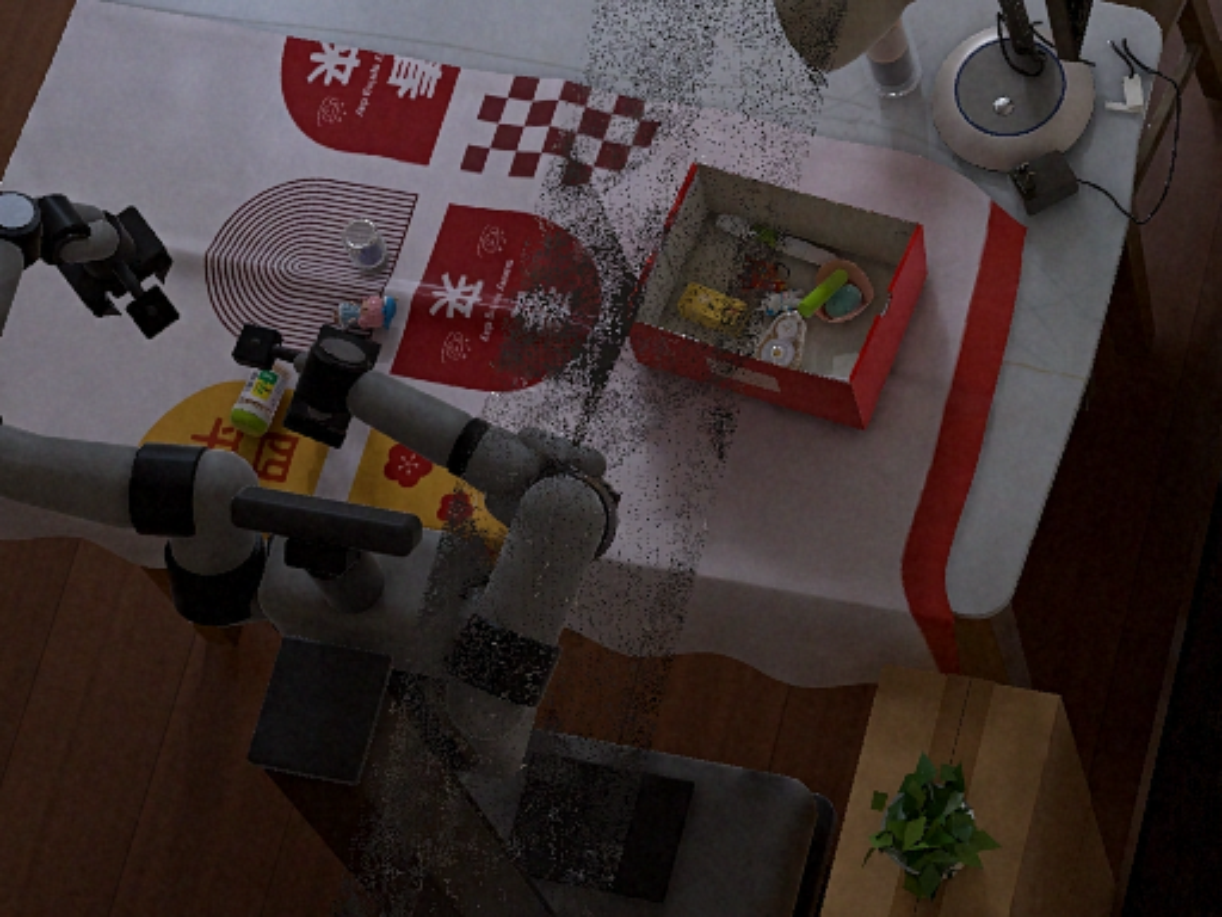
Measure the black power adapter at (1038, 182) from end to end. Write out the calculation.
True span ≈ 6.6 cm
Edge pixels: (1014, 195), (1069, 167)
Span in pixels = √((1069 − 1014)² + (195 − 167)²) = 62 px
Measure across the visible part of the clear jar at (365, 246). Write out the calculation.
True span ≈ 5.6 cm
Edge pixels: (353, 222), (375, 266)
Span in pixels = √((375 − 353)² + (266 − 222)²) = 49 px
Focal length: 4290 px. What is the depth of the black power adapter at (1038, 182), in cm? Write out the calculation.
Depth = focal length × true span / span in pixels = 4290 × 6.6 / 62 = 456.7 cm
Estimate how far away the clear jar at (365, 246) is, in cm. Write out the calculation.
Depth = focal length × true span / span in pixels = 4290 × 5.6 / 49 = 490.3 cm
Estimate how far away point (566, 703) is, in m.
5.256
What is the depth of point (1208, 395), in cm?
524.7
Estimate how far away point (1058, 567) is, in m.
5.198
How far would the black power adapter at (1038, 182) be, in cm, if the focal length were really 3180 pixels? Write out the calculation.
Depth = focal length × true span / span in pixels = 3180 × 6.6 / 62 = 338.5 cm
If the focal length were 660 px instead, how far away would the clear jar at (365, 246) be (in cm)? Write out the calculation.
Depth = focal length × true span / span in pixels = 660 × 5.6 / 49 = 75.4 cm
